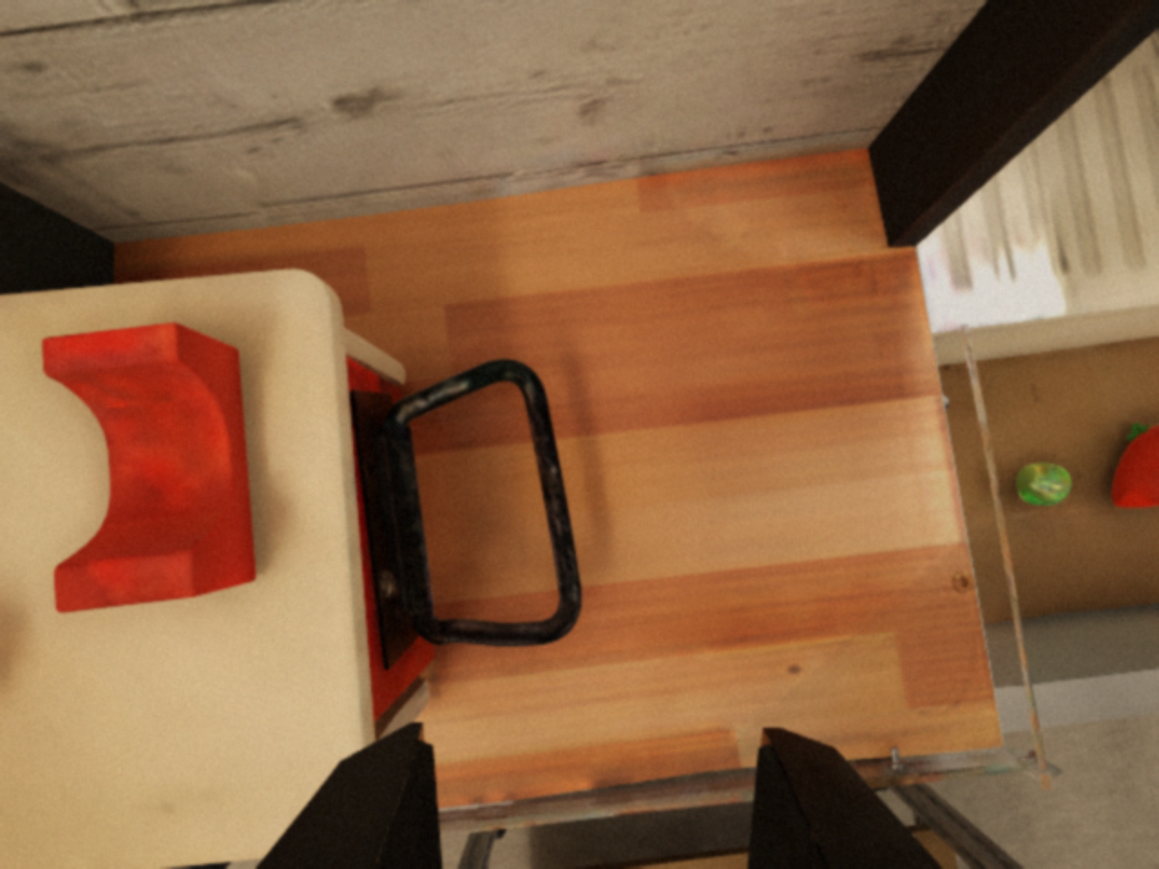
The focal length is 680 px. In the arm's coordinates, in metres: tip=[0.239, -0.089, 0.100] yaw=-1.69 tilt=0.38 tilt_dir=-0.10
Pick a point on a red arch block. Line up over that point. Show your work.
Red arch block: pixel (162, 401)
Where the gripper would land: (588, 592)
Error right in the picture ≈ -0.102 m
Error up in the picture ≈ 0.062 m
Picture right, in the arm's axes = (cos(yaw), sin(yaw)) = (cos(-1.69), sin(-1.69)) = (-0.119, -0.993)
Picture up, in the arm's axes = (-sin(yaw), cos(yaw)) = (0.993, -0.119)
Move = error right · picture right + error up · picture up = -0.102 · (-0.119, -0.993) + 0.062 · (0.993, -0.119) = (0.074, 0.094) m
Goal = tip + move = (0.239, -0.089) + (0.074, 0.094) = (0.313, 0.005) m
Distance to move = √(0.074² + 0.094²) = 0.120 m
Lined up before moving (within 0.02 m)? 0.120 ≥ 0.02, so no
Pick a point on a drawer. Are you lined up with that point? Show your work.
Drawer: pixel (395, 582)
Where the gripper would land: (588, 592)
Error right in the picture ≈ -0.065 m
Error up in the picture ≈ 0.011 m
Picture right, in the arm's axes = (cos(yaw), sin(yaw)) = (cos(-1.69), sin(-1.69)) = (-0.119, -0.993)
Picture up, in the arm's axes = (-sin(yaw), cos(yaw)) = (0.993, -0.119)
Move = error right · picture right + error up · picture up = -0.065 · (-0.119, -0.993) + 0.011 · (0.993, -0.119) = (0.019, 0.063) m
Goal = tip + move = (0.239, -0.089) + (0.019, 0.063) = (0.258, -0.026) m
Distance to move = √(0.019² + 0.063²) = 0.066 m
Lined up (within 0.02 m)? 0.066 ≥ 0.02, so no
